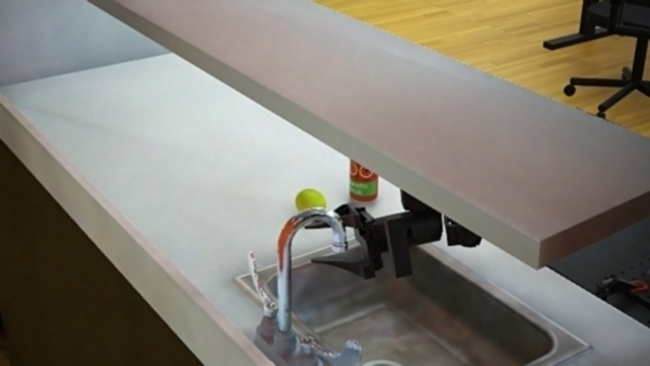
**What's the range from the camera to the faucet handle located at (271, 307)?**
Approximately 1.4 metres.

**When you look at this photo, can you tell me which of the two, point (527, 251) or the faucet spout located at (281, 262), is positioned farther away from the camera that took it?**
The faucet spout located at (281, 262).

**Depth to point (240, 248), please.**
Approximately 1.7 metres.

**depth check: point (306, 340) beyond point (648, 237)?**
No.

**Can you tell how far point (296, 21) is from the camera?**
Approximately 1.2 metres.

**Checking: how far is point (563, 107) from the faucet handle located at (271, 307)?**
Approximately 0.6 metres.

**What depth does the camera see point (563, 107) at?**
Approximately 0.9 metres.

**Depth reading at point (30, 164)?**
Approximately 1.9 metres.

